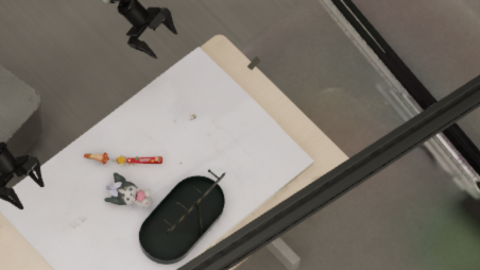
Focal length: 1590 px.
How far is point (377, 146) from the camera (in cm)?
280.2
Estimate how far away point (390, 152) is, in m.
2.798
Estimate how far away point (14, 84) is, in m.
5.100
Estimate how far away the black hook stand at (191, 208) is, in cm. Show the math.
True span ≈ 32.4 cm
Opposite edges: (147, 258), (224, 172)
Span in the image = √((224 - 147)² + (258 - 172)²) = 115 px
Depth = focal length · true span / span in the image = 1590 · 32.4 / 115 = 448.0 cm
